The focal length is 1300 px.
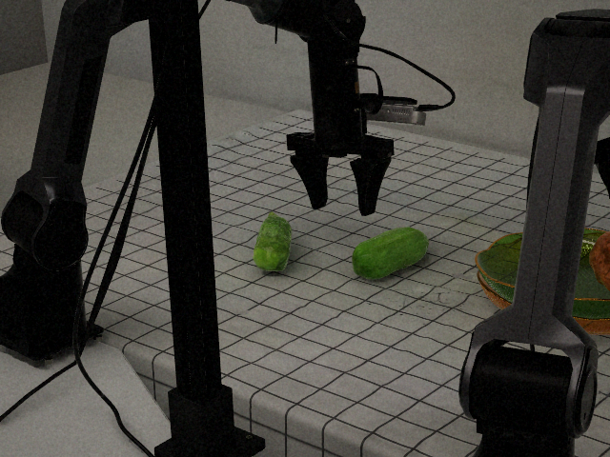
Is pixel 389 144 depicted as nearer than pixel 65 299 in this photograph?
No

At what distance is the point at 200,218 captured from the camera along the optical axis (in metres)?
1.12

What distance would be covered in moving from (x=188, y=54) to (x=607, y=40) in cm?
33.9

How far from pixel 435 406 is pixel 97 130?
1.09 m

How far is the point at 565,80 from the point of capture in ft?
3.35

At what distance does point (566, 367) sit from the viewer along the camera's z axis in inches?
39.03

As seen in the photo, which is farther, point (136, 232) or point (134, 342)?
point (136, 232)

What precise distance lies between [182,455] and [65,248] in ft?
0.93

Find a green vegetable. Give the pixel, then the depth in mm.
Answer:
(268, 242), 1571 mm

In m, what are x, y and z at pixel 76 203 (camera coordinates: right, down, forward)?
(-0.237, -0.026, 1.349)

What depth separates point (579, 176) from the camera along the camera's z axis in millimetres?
1014

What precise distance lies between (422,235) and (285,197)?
303mm

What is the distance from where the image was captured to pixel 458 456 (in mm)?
1187

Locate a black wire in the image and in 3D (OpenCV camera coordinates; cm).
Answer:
(91,268), at (-18.5, 3.4, 113.1)

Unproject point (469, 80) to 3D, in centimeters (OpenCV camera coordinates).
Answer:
(25.3, -22.8, 200.3)

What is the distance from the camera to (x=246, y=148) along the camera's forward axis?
205.9cm

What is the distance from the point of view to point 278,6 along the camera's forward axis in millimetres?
1434

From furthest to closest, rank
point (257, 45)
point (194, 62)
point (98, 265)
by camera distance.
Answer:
point (257, 45), point (98, 265), point (194, 62)

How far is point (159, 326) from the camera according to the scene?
1464mm
